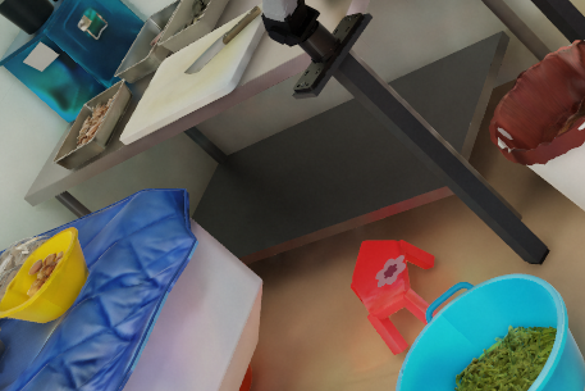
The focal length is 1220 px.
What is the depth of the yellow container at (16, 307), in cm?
265.8
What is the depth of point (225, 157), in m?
3.934
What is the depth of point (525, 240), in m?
2.608
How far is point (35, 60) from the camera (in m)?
3.533
